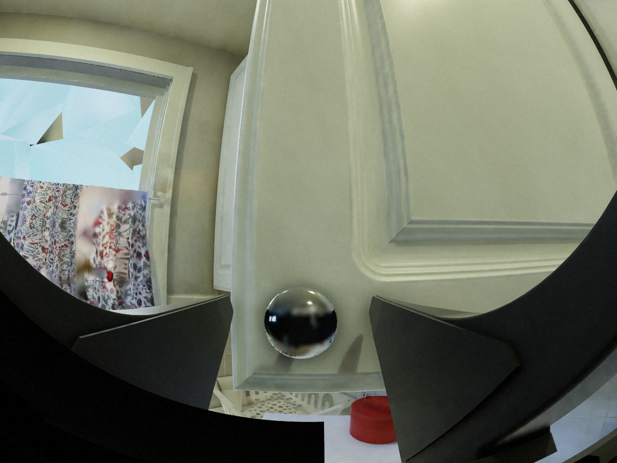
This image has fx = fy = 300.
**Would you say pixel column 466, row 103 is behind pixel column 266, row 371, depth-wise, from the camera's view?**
yes

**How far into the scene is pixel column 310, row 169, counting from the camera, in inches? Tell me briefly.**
The z-distance from the camera to pixel column 310, row 169 is 5.7in.

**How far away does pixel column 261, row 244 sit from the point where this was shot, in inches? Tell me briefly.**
The estimated depth of pixel column 261, row 244 from the camera is 5.5in.

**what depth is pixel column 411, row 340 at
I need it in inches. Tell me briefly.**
The camera is separated from pixel column 411, row 340 by 3.0in.

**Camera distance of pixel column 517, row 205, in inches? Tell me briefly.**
Pixel column 517, row 205 lies at roughly 5.6in from the camera.

